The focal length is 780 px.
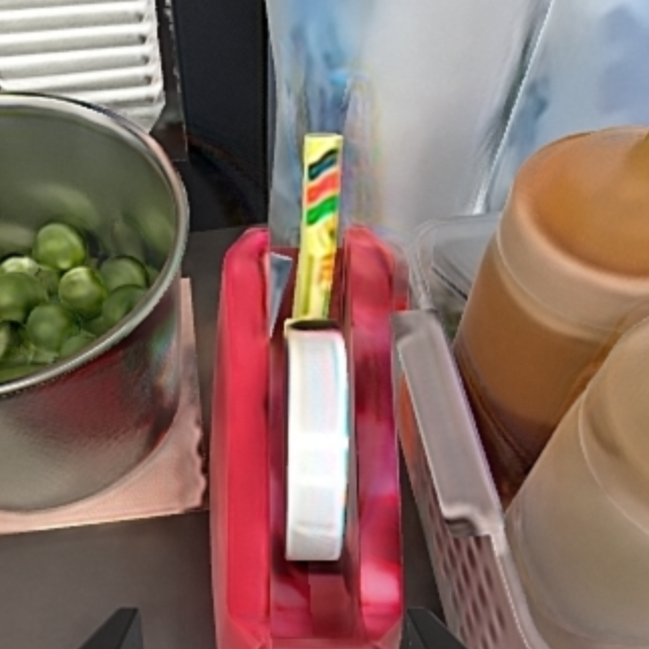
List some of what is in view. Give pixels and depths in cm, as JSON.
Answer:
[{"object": "red tape dispenser", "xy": [279, 398], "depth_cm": 33.8}, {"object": "pink cloth", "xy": [170, 482], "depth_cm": 34.1}, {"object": "plastic bottle basket", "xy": [428, 430], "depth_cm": 23.2}, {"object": "yellow striped stick", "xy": [315, 248], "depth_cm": 30.7}]

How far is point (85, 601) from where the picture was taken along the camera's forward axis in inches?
12.01

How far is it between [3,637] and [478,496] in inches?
8.05

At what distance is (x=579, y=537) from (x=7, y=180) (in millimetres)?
295

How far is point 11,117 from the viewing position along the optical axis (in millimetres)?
342

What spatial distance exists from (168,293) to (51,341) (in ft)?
0.270

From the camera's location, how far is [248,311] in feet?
0.937

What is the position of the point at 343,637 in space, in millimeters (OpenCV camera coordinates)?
(6, 113, 269)

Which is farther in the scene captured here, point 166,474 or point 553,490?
point 166,474

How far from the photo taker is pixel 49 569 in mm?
313

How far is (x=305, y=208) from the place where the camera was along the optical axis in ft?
0.996

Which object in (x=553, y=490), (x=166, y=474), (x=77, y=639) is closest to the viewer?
(x=553, y=490)

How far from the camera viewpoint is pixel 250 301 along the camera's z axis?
0.287 m

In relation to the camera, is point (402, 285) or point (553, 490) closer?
point (553, 490)

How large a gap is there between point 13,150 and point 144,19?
0.279 feet

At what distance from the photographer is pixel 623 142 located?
0.215 metres

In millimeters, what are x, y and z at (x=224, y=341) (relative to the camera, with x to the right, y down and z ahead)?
(-38, 8, 292)

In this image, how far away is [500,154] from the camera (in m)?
0.363
